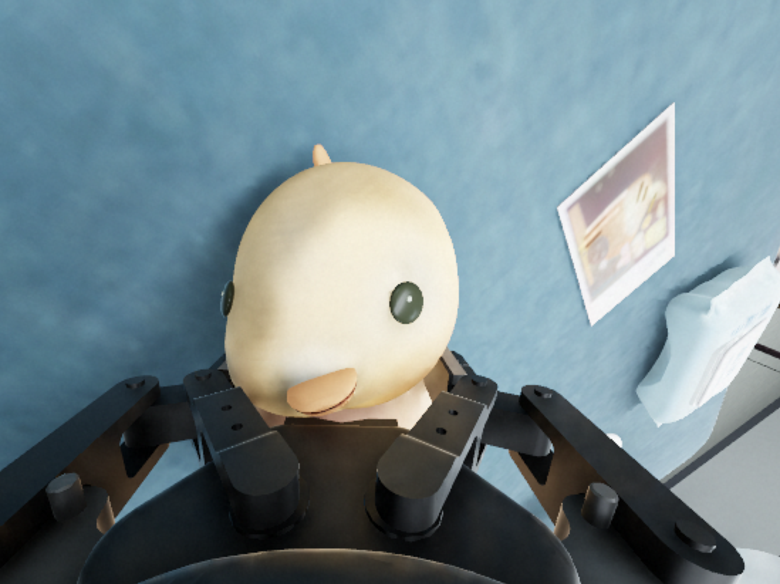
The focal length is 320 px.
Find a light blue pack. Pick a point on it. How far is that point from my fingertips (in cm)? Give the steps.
Where the fingertips would meet: pixel (345, 356), depth: about 15.4 cm
Light blue pack: pixel (692, 353), depth: about 30.7 cm
Forward = object depth - fingertip depth = 30.7 - 15.4 = 15.3 cm
Right of the fingertips: about 33.1 cm
Down from the fingertips: about 1.6 cm
Total distance = sqrt(forward^2 + right^2 + down^2) = sqrt(15.3^2 + 33.1^2 + 1.6^2) = 36.5 cm
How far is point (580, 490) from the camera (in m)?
0.07
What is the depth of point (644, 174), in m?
0.22
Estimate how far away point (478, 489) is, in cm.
6.5
